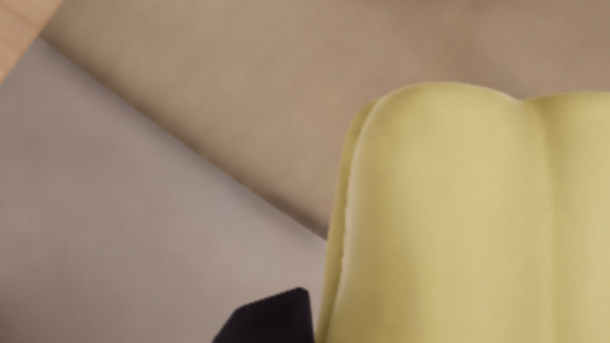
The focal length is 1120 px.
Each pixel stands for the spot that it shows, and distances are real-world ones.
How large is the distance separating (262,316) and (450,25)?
0.142 metres

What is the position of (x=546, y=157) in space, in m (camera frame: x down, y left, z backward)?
(-0.001, -0.026, -0.120)

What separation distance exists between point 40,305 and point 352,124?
0.330 feet

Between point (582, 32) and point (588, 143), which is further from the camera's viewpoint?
point (582, 32)

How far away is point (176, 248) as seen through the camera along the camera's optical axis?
0.258m

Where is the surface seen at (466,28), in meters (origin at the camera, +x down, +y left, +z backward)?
(-0.034, -0.038, -0.262)

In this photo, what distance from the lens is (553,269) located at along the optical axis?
11.7cm

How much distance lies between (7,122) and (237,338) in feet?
0.443

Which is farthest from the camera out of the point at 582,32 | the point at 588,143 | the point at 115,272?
the point at 582,32

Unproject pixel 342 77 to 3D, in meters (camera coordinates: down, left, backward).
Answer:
(-0.023, -0.009, -0.272)

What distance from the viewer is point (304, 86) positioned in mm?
275

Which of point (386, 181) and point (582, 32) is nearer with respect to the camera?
point (386, 181)

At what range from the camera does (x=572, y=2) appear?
0.257 meters

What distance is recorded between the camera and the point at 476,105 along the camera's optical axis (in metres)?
0.121

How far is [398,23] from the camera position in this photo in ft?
0.864

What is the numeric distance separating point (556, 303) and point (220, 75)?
170 millimetres

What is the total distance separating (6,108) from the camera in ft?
0.828

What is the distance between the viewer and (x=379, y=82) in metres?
0.272

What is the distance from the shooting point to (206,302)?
9.91 inches

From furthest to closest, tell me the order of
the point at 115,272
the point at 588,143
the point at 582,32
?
the point at 582,32, the point at 115,272, the point at 588,143

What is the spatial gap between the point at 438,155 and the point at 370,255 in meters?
0.014
